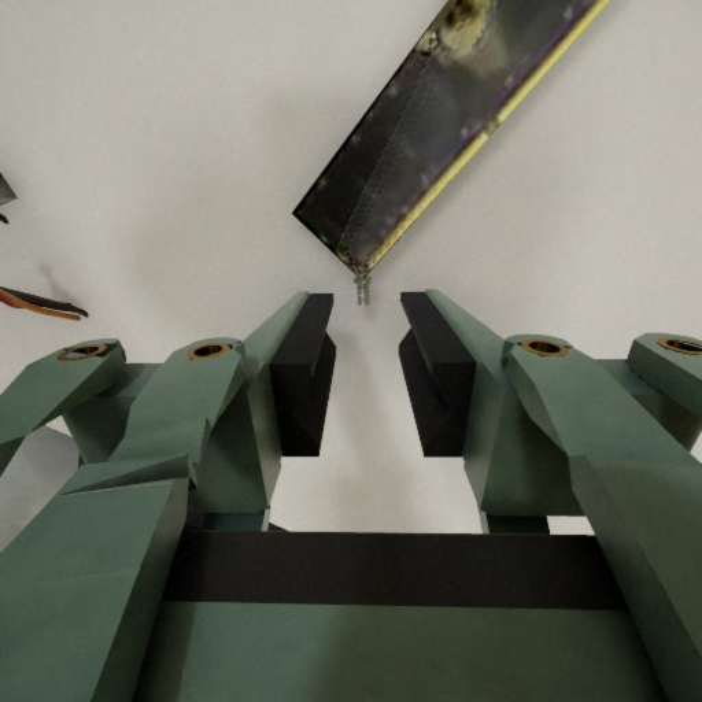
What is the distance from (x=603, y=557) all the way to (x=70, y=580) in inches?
1.39

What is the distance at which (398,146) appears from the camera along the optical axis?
0.090m

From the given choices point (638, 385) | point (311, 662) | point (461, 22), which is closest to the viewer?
point (311, 662)

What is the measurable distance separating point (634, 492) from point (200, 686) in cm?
3.0

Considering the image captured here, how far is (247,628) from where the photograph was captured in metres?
0.020

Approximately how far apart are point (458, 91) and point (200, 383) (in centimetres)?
9.8

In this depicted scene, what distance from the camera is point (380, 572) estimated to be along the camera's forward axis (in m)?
0.023

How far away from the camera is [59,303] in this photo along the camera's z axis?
0.362 feet

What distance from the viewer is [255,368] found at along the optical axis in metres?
0.052

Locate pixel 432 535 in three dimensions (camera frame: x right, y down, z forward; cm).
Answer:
(0.6, 1.5, 2.5)

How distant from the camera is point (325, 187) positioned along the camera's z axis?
95 millimetres

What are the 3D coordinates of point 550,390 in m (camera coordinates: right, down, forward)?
(0.023, 0.004, 0.036)

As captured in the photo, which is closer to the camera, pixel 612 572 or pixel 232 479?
pixel 612 572

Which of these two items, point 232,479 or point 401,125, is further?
point 401,125

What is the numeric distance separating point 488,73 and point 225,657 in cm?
11.9

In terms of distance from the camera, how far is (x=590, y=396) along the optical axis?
3.5 cm

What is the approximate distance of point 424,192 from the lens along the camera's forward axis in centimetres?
9.5
